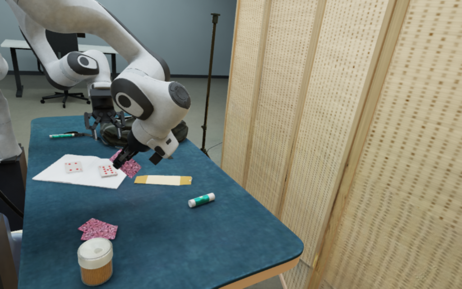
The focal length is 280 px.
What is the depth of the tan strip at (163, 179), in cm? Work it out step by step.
Real size ~ 21.5 cm
Endpoints: (135, 179), (191, 180)
Size in the image = sqrt((191 - 135)**2 + (180 - 179)**2) = 56 px
Depth = focal length * real size / size in the image = 280 * 21.5 / 56 = 107.5 cm
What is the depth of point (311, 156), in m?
1.325
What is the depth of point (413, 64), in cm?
83.8
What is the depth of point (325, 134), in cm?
120.3
